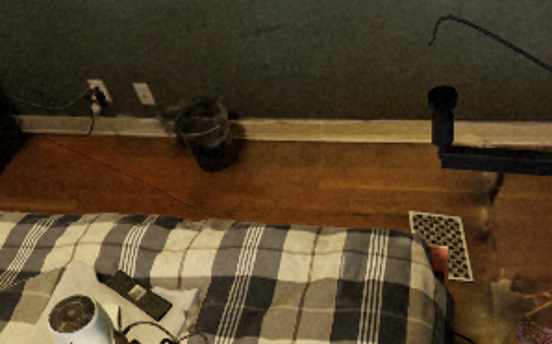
how far away is the spot at pixel 426,189 from the camera in this shot
(Unit: meters) A rough figure will do.
=> 2.4
Range to the waste bin at pixel 217,145, in meters? A rough figure will do.
=> 2.6
How far does the camera sit from the black remote at pixel 121,282, in meters? A rough figure will do.
=> 1.5
Next: the spot at pixel 423,313 or the spot at pixel 493,30, which is closer to the camera?
=> spot at pixel 423,313
Farther one, the spot at pixel 458,150 or the spot at pixel 343,54?
=> spot at pixel 343,54
i need the depth for the spot at pixel 482,89
(Unit: meters) A rough figure will do.
=> 2.4
How far off is the spot at pixel 304,76 from whoever took this picture, in meters? A rough figure will do.
=> 2.5
